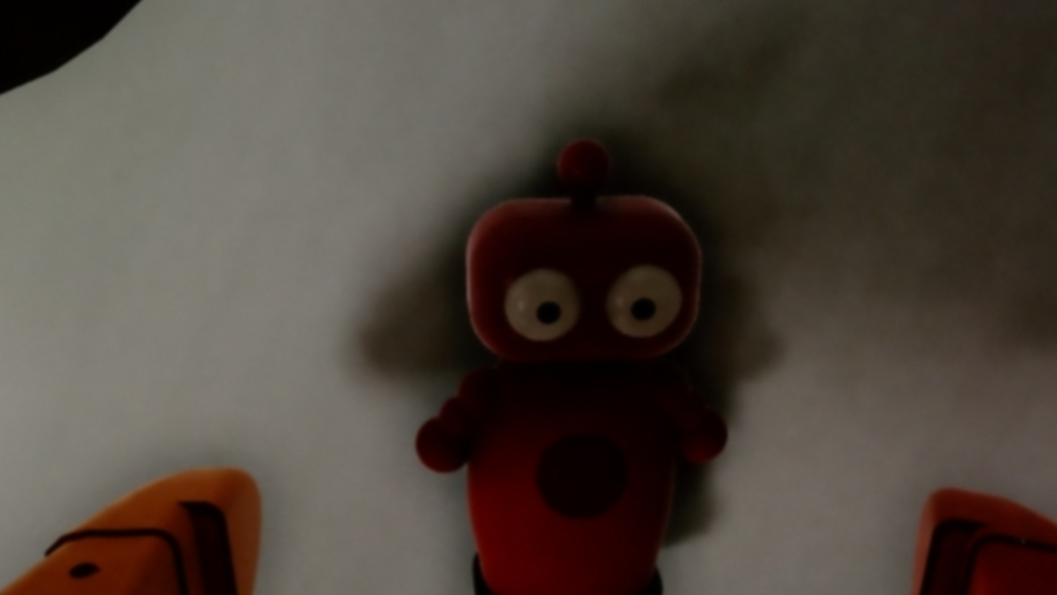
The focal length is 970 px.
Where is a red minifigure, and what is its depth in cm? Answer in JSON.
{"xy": [560, 328], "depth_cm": 6.8}
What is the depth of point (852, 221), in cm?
8.5
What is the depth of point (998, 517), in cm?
6.1
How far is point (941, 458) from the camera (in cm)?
9.3
